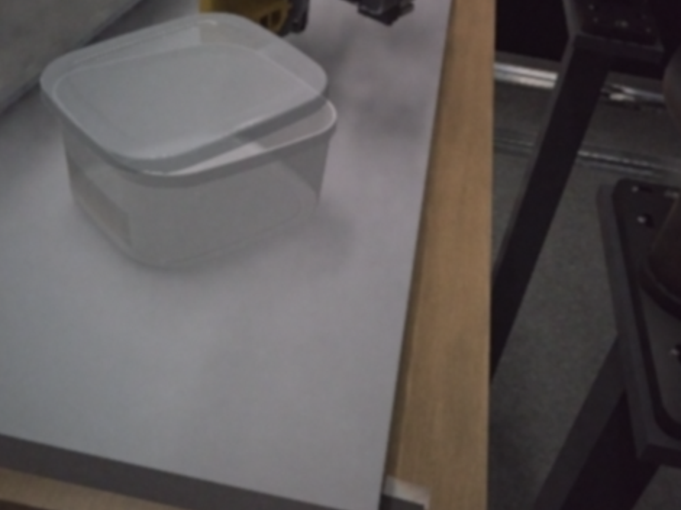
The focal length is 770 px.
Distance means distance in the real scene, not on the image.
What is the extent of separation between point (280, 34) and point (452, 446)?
28.2cm

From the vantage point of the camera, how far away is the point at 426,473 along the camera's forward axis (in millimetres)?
333

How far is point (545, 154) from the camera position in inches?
33.78

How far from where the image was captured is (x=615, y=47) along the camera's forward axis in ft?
2.259

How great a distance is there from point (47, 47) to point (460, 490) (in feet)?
1.272

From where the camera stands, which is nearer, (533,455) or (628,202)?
(628,202)

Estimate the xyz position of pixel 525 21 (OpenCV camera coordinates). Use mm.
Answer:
(399, -505, 1655)

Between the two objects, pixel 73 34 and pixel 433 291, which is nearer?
pixel 433 291

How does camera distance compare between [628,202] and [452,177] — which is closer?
[628,202]

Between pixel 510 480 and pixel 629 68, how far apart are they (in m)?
1.024

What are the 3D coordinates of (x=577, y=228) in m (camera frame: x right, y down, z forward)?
(0.488, -0.055, 1.582)

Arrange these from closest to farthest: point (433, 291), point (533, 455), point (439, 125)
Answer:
point (433, 291) < point (439, 125) < point (533, 455)

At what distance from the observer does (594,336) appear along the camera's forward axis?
133.2cm

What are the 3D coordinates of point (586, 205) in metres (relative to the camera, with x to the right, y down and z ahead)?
(0.529, -0.108, 1.654)

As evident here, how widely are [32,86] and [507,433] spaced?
2.859 ft

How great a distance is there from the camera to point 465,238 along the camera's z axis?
469 millimetres

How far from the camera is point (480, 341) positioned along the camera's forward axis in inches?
15.78

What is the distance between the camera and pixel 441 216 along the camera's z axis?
0.484 metres

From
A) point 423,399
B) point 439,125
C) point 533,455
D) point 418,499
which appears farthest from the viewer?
point 533,455

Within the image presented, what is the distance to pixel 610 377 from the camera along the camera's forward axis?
45.6cm

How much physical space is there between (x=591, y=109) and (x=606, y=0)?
0.394 feet

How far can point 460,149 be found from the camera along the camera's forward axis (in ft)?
1.808

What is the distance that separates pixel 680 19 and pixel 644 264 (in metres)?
1.420
